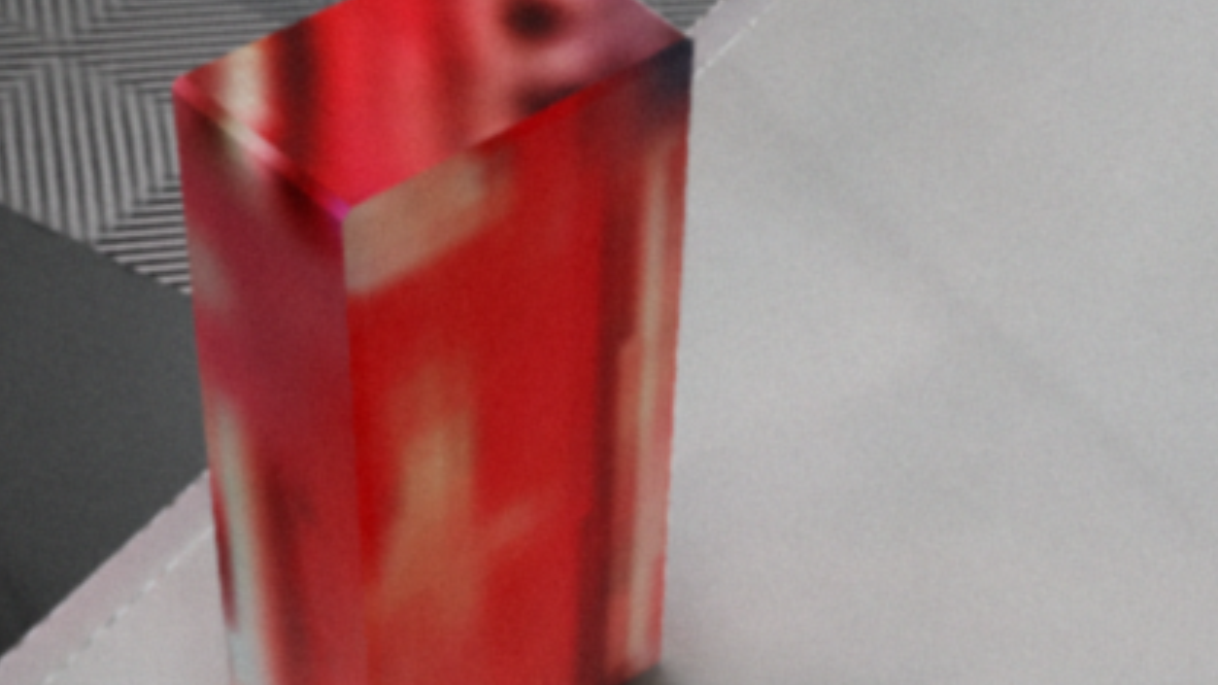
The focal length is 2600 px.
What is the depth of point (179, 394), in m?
1.255
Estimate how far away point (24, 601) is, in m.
1.158
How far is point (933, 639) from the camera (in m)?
0.317
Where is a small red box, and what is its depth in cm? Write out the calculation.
Pixel: (458, 517)
Opposite edges: (201, 405), (678, 358)
Size in the image = √((678 - 201)² + (405 - 358)²) = 479 px
Actual size ≈ 4.8 cm
Distance = focal length · actual size / size in the image = 2600 · 4.8 / 479 = 26.1 cm
